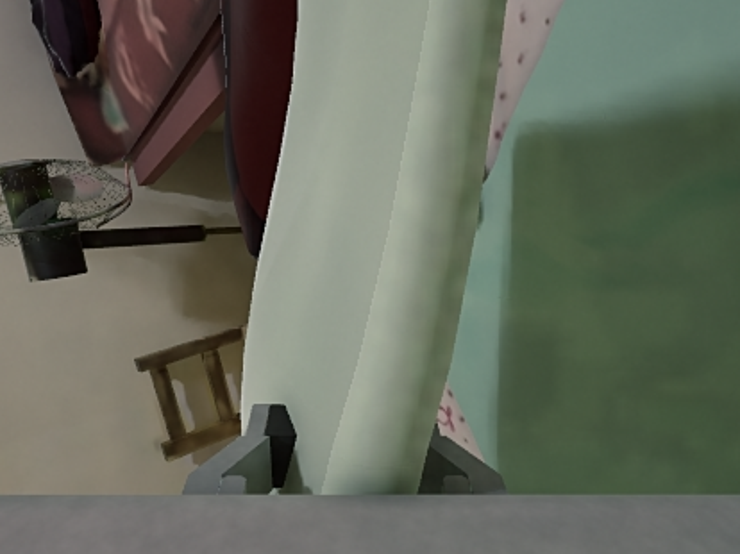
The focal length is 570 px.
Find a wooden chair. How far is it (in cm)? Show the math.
Pixel: (218, 385)
Endpoints: (190, 341), (221, 441)
Apparent span = sqrt((221 - 190)^2 + (441 - 341)^2) = 105 px
Physical span ≈ 31.2 cm
Depth = focal length * physical span / apparent span = 570 * 31.2 / 105 = 169.4 cm
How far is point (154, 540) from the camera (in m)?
0.105
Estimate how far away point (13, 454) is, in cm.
151.7
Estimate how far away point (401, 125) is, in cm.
10.8
